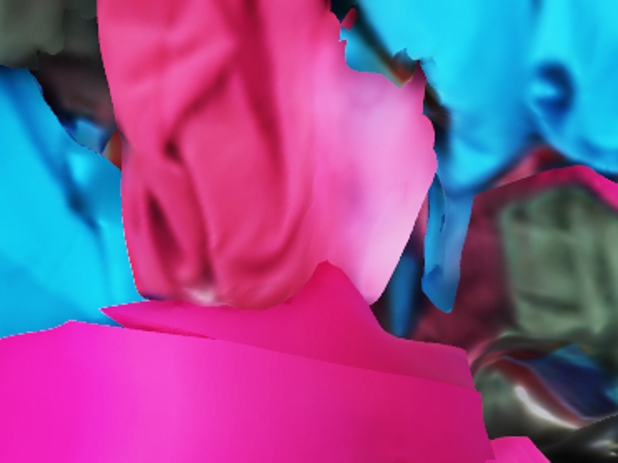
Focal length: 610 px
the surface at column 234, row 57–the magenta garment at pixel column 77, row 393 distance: 4.1 in
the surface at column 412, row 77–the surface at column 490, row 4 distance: 1.3 in
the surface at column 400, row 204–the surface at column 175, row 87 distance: 3.2 in
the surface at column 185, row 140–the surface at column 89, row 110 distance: 1.6 in
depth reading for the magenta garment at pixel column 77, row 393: 7.0 in
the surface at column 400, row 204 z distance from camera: 7.9 in
